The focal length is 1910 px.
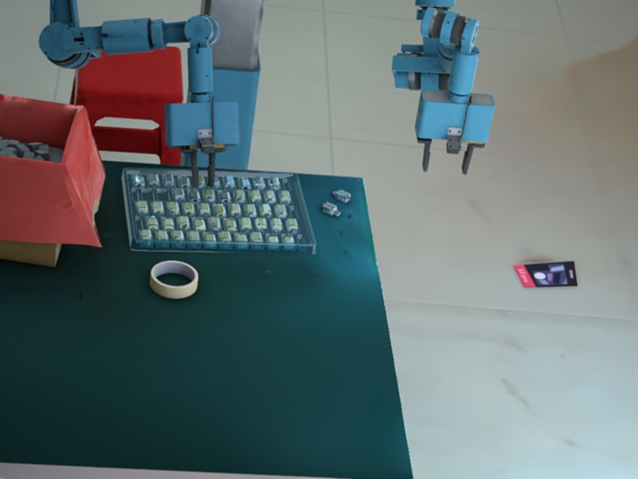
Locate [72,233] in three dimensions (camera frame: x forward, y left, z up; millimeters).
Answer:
(3479, 449, 11)

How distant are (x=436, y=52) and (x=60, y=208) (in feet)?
2.942

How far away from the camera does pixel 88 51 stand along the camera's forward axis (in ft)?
12.559

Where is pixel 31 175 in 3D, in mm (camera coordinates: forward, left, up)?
(3443, 519, 115)

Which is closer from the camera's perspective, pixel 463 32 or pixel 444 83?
pixel 463 32

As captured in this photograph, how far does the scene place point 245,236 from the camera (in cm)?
369.2

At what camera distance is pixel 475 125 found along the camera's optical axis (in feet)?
12.211

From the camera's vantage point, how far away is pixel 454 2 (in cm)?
390.4

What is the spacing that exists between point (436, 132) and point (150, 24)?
61.0 cm

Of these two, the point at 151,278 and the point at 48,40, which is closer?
the point at 151,278

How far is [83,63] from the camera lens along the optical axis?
3940 millimetres

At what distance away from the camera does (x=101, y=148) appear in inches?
200.79

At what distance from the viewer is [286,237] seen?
145.94 inches

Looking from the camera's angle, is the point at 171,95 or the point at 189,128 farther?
the point at 171,95

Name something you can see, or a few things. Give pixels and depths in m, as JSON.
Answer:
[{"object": "masking tape roll", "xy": [179, 290], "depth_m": 3.514}, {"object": "printed card", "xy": [552, 276], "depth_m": 5.094}]

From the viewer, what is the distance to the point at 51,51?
381.9 cm

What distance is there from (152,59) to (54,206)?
4.747 ft

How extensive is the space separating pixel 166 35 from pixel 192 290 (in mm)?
570
